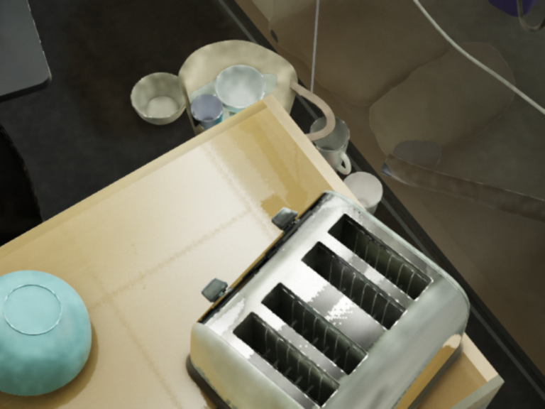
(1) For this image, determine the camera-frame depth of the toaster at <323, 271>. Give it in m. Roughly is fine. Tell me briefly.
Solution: Looks like 1.3 m.
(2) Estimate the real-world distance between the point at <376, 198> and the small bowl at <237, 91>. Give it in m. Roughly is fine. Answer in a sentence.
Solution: It's about 0.4 m.
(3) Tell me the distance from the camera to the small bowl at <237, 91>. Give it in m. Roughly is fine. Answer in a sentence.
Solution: The depth is 2.3 m.
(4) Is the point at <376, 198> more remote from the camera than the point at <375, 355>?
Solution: yes
